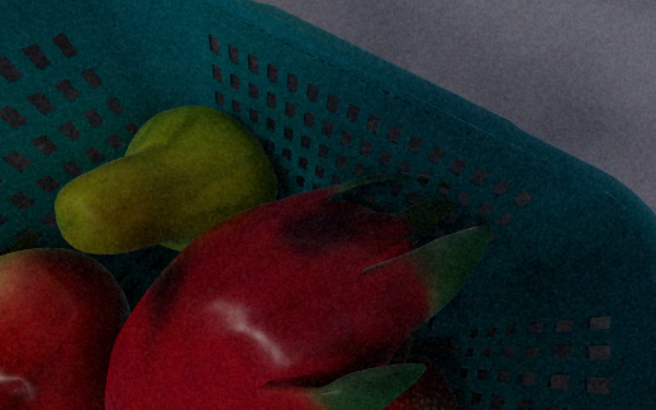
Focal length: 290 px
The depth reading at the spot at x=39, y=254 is 13.1 centimetres.
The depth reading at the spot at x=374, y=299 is 9.0 centimetres.
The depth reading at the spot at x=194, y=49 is 16.1 centimetres.
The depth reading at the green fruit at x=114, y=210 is 11.8 centimetres.
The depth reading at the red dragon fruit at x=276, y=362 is 8.4 centimetres.
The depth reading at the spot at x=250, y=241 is 9.8 centimetres.
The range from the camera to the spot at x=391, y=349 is 9.8 centimetres.
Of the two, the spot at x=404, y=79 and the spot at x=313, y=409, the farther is the spot at x=404, y=79.
